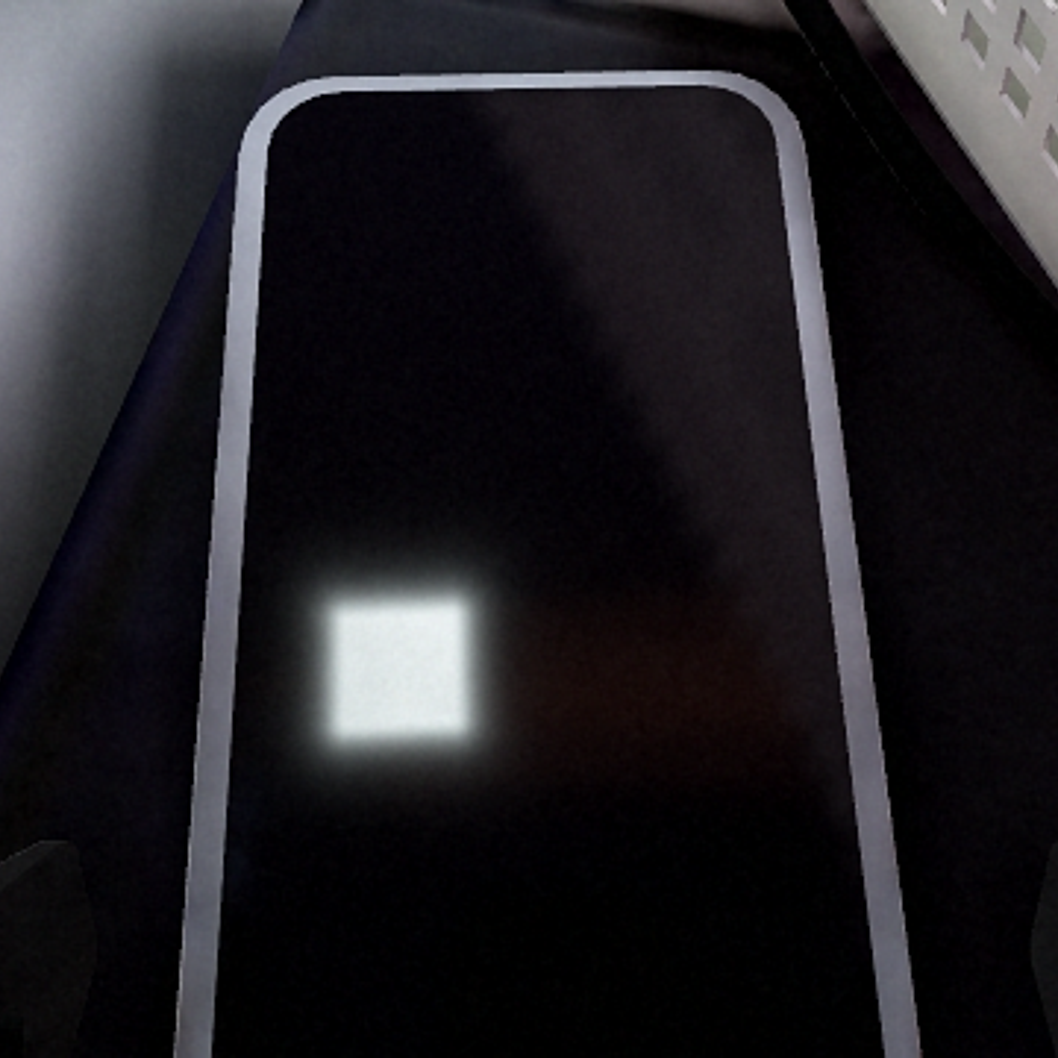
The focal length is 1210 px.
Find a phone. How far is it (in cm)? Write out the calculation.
Position in the image: (477, 689)
Opposite edges: (209, 564), (857, 564)
Span in the image = 857 - 209 = 648 px
Physical span ≈ 7.7 cm
Distance from the camera = focal length × physical span / span in the image = 1210 × 7.7 / 648 = 14.4 cm
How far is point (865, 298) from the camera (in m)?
0.17
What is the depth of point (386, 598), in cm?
14.2
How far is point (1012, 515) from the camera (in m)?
0.16
